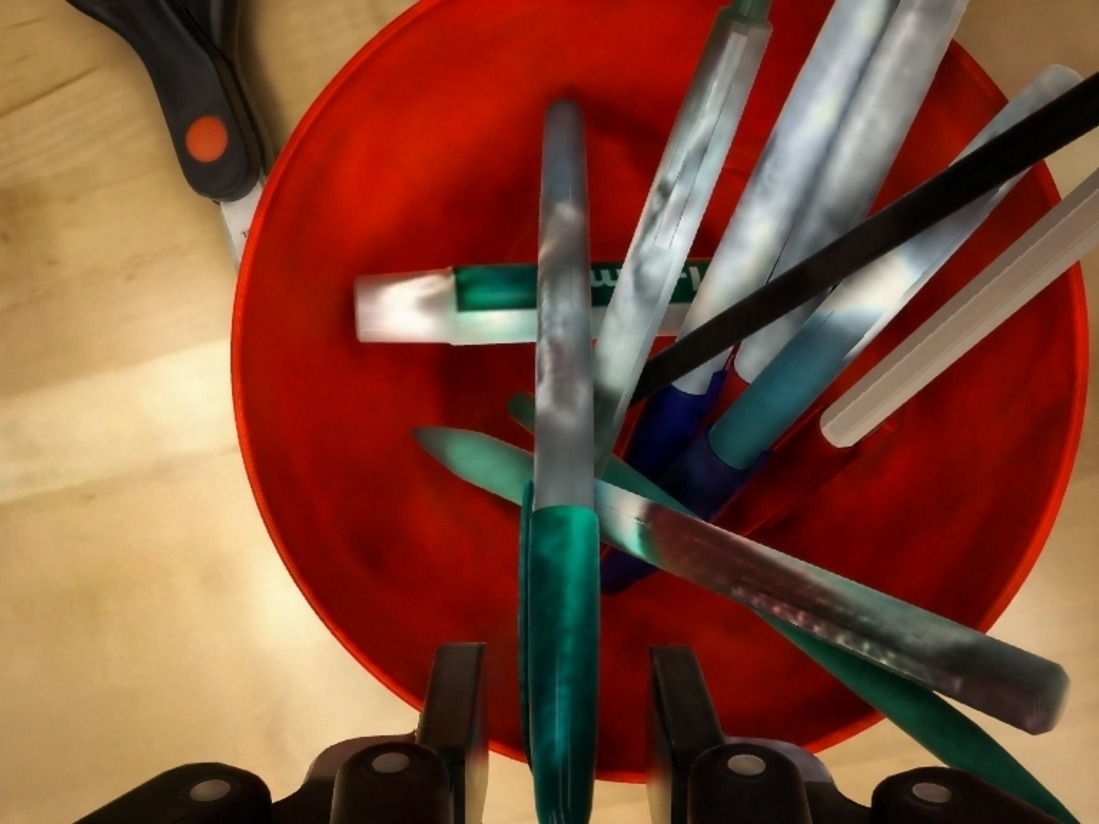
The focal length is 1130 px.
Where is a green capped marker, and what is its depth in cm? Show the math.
Position in the image: (561, 175)
Edge pixels: (536, 304), (590, 304)
Size in the image = 590 - 536 = 54 px
Physical size ≈ 1.0 cm
Depth = focal length · physical size / size in the image = 1130 · 1.0 / 54 = 20.9 cm
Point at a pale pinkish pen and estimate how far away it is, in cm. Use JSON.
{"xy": [917, 356], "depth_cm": 18.8}
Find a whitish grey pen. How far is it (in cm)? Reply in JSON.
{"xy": [646, 258], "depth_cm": 19.5}
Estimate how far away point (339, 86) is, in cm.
19.0
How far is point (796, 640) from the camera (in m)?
0.18
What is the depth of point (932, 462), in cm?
22.6
